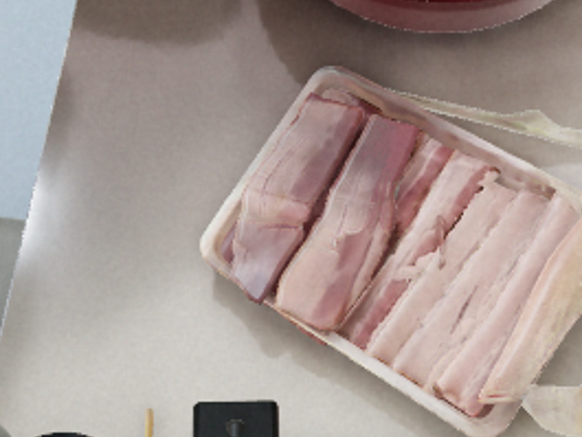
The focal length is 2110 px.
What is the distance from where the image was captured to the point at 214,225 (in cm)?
125.3

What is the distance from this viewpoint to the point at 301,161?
1.270 meters

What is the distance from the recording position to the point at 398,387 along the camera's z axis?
119.4 cm

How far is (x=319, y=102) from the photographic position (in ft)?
4.240

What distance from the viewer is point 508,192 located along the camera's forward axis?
127.0cm

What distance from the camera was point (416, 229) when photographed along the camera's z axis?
1.257 meters

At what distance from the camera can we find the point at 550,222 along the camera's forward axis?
1.246 meters

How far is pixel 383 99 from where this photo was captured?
130.1 cm

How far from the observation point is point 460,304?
48.39 inches
